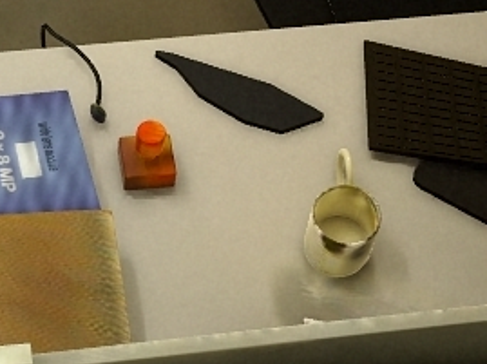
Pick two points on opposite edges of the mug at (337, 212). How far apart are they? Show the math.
Actual size ≈ 9.3 cm
Opposite edges: (313, 204), (379, 226)
Apparent size = sqrt((379 - 313)^2 + (226 - 204)^2) = 70 px
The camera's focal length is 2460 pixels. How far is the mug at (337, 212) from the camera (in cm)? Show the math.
Depth = focal length * actual size / apparent size = 2460 * 9.3 / 70 = 326.8 cm
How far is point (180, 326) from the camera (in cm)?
321.0
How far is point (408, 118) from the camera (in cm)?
335.5
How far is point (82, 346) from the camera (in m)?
3.107
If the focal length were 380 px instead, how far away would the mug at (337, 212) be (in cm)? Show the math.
Depth = focal length * actual size / apparent size = 380 * 9.3 / 70 = 50.5 cm
